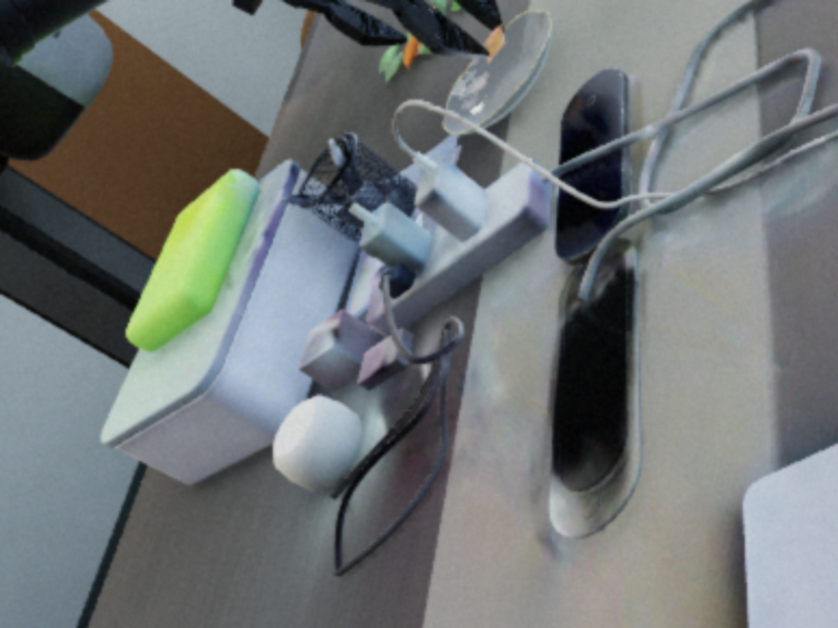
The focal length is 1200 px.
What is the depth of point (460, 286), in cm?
105.3
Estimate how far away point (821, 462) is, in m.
0.62
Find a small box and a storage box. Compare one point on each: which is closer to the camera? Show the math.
Small box: pixel (345, 351), depth ≈ 109.7 cm
Storage box: pixel (156, 375), depth ≈ 120.8 cm
Depths: 109.7 < 120.8
Answer: small box
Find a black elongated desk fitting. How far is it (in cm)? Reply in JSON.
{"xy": [596, 499], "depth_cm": 75.4}
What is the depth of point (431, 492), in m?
0.91
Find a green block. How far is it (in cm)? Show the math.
Position in the image: (213, 219)
Edge pixels: (154, 350), (237, 169)
Size in pixels = √((237 − 154)² + (350 − 169)²) = 199 px
Actual size ≈ 21.0 cm
Distance = focal length × actual size / size in pixels = 1200 × 21.0 / 199 = 126.6 cm
